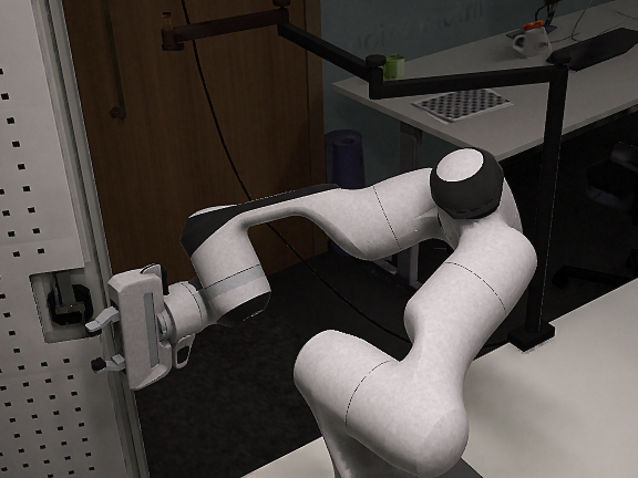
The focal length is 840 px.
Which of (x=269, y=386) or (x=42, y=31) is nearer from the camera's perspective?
(x=42, y=31)

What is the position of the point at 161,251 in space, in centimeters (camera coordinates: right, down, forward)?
(-54.9, 4.4, 296.9)

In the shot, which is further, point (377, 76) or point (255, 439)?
point (255, 439)

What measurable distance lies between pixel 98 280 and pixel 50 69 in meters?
0.377

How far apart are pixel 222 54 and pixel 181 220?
1.941ft

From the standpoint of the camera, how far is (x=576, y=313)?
1793 millimetres

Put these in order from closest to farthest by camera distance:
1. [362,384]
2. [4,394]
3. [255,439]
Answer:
[362,384]
[4,394]
[255,439]

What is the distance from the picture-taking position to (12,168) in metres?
1.314

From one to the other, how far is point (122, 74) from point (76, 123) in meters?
1.372

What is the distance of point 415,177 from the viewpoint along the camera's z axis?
1.258 m

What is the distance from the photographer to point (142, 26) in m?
2.588

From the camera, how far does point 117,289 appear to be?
124.5cm

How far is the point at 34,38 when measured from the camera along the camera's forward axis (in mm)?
1225

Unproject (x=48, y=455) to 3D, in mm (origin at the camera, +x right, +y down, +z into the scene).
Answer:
(-507, 406, 1608)

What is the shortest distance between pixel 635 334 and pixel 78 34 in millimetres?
1737

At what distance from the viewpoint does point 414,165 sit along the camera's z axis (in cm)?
292.4

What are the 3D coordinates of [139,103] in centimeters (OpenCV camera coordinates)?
(-56.6, -42.7, 268.6)

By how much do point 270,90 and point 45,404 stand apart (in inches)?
66.21

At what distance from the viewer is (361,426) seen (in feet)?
3.300

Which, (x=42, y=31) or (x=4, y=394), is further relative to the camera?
(x=4, y=394)

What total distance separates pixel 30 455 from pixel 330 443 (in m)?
0.772

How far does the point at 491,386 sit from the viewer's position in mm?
1601

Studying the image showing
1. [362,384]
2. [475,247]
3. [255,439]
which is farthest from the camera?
[255,439]
